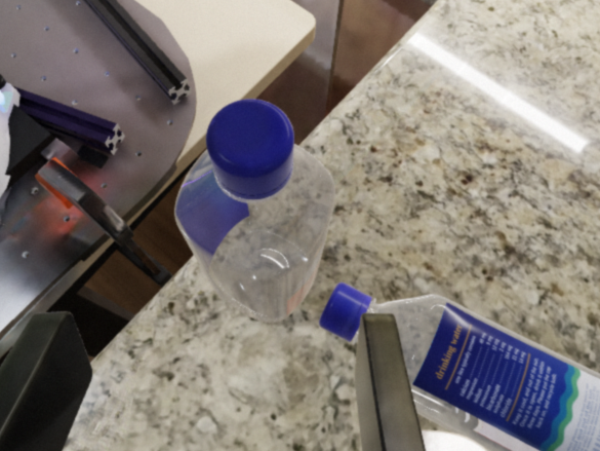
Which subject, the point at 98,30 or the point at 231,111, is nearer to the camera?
the point at 231,111

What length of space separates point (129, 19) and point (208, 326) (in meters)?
0.29

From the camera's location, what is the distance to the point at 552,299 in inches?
12.90

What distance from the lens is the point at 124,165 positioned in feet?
1.33

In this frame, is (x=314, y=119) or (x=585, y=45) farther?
(x=314, y=119)

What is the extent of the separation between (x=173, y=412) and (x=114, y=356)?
5.3 cm

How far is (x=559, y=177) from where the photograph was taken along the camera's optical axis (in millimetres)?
361

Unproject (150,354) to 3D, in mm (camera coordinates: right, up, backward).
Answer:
(-97, -84, -308)

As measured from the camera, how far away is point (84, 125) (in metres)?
0.40

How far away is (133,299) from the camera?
117.7 centimetres

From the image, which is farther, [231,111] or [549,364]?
[549,364]

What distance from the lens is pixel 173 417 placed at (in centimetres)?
29.5

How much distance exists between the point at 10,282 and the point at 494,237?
364mm

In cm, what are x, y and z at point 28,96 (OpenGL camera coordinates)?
(-22.7, 10.8, -39.7)

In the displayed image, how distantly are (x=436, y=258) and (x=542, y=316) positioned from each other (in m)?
0.08

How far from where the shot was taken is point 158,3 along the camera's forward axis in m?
0.47

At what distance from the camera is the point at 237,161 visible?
15.7 centimetres

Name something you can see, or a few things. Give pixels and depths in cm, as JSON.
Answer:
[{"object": "water bottle", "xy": [279, 243], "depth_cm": 19.3}]
